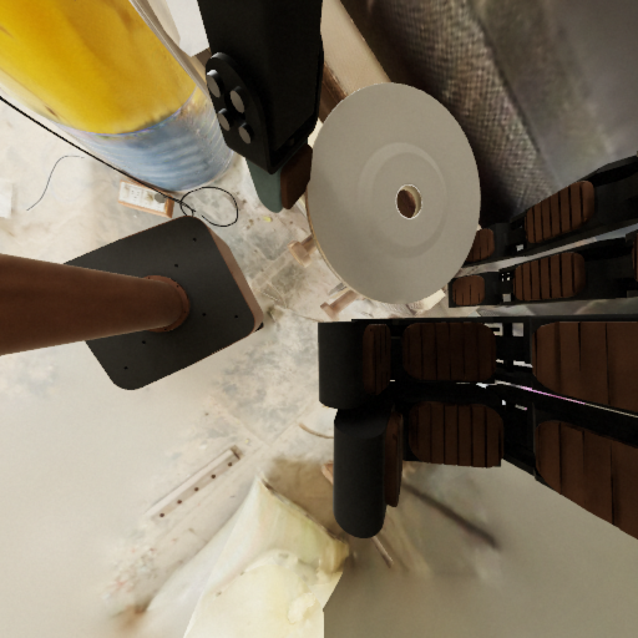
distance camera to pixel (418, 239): 101 millimeters
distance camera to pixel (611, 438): 40 millimeters
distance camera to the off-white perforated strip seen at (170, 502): 953 millimeters
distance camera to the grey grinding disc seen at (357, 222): 93 millimeters
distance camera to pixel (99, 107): 491 millimeters
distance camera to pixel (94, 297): 355 millimeters
